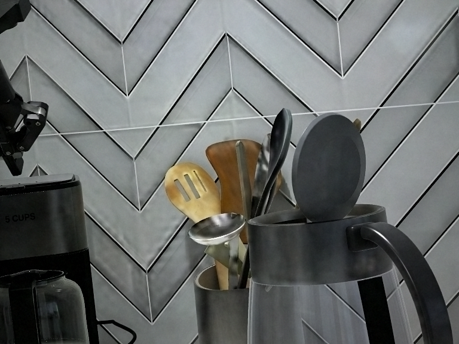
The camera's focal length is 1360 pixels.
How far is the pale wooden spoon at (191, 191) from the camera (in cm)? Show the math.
Actual size ≈ 5.9 cm
Opposite edges: (169, 200), (215, 183)
Apparent size = √((215 - 169)² + (200 - 183)²) = 49 px
Depth = focal length × actual size / apparent size = 1360 × 5.9 / 49 = 163.8 cm
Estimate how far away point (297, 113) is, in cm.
164.5
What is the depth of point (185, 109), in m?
1.714
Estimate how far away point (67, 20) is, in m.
1.777
